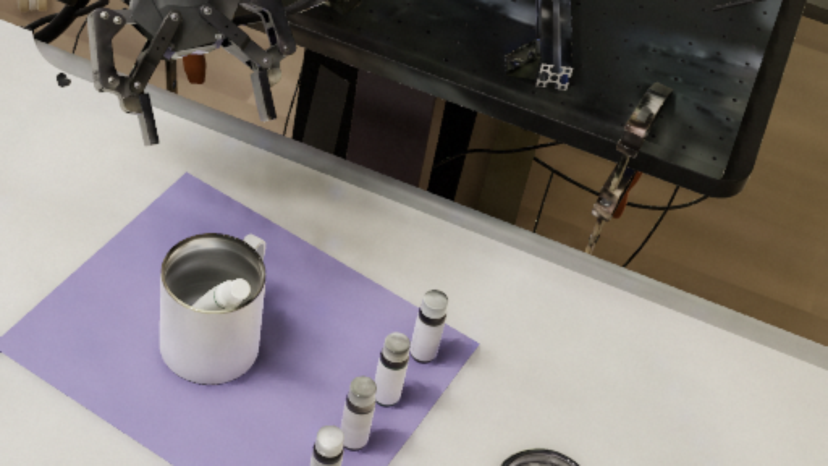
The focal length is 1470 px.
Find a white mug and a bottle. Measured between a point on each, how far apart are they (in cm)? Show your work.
White mug: at (215, 259), depth ≈ 123.2 cm
Bottle: at (395, 379), depth ≈ 120.7 cm
Difference across the image ≈ 18.0 cm
Depth difference = 123.2 − 120.7 = 2.5 cm
Straight-line distance = √(difference across the image² + depth difference²) = √(18.0² + 2.5²) = 18.2 cm
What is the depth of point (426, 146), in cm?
154.2
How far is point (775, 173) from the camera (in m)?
2.563
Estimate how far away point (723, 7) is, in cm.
141.4
